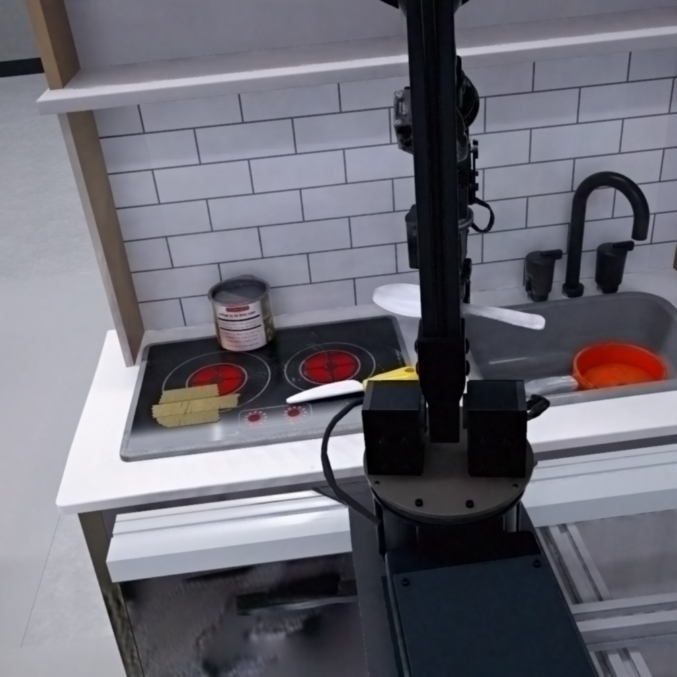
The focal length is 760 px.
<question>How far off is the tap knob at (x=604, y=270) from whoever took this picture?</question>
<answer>834 millimetres</answer>
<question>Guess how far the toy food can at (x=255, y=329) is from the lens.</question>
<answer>789 millimetres</answer>
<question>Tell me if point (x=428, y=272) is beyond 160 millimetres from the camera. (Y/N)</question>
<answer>Y</answer>
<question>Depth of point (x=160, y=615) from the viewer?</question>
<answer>718 millimetres</answer>
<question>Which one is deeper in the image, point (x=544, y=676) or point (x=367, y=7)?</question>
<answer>point (x=367, y=7)</answer>
